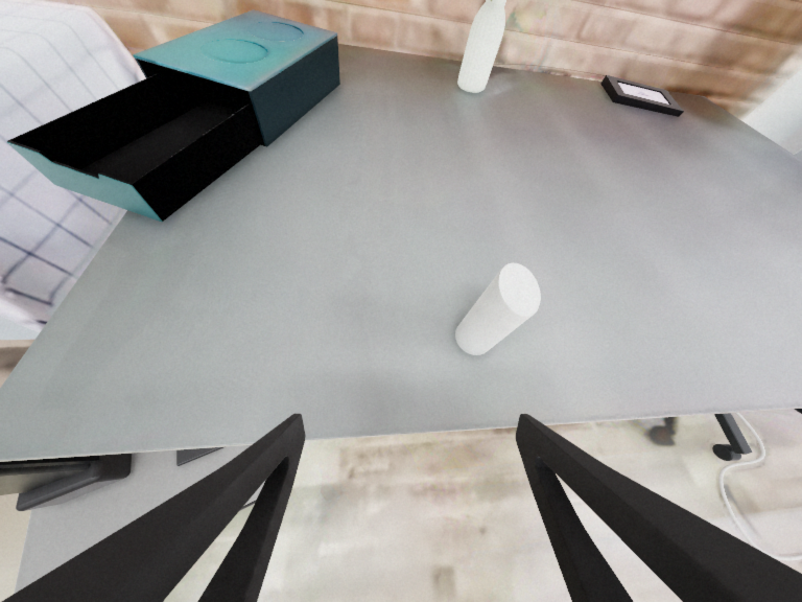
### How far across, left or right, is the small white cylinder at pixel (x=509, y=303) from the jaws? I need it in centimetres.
Just about 6.3 cm to the right.

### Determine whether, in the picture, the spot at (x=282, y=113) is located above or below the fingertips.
In the picture, the spot at (x=282, y=113) is above the fingertips.

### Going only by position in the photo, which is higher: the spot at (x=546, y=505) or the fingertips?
The fingertips are higher in the photo.

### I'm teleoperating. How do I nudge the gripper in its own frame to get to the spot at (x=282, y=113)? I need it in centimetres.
Go 17.1 cm to the left, 20.9 cm up and 34.1 cm forward.

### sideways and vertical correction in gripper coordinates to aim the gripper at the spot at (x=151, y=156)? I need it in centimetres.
The sideways and vertical offset from the gripper's axis to the spot at (x=151, y=156) is 30.7 cm to the left and 14.4 cm up.

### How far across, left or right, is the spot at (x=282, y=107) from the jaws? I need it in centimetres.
Just about 17.0 cm to the left.

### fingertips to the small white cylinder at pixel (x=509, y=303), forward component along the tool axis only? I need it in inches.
Roughly 2.5 in ahead of the tips.

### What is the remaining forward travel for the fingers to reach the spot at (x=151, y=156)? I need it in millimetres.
About 265 mm, forward only.

